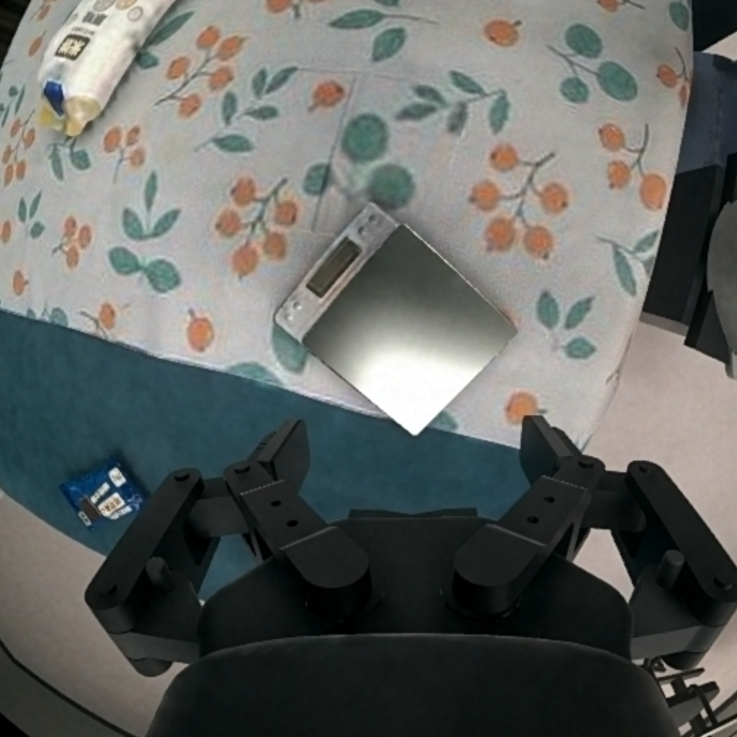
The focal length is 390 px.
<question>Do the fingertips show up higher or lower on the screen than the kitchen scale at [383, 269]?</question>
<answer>Lower</answer>
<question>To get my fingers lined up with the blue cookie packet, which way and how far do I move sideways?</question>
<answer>Left by 30.9 centimeters</answer>
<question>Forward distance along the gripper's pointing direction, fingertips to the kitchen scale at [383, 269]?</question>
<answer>Approx. 9.1 centimeters</answer>
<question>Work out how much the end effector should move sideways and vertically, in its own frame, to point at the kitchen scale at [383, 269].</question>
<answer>Left by 1.8 centimeters, up by 6.3 centimeters</answer>
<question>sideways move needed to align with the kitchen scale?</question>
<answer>Left by 1.8 centimeters</answer>
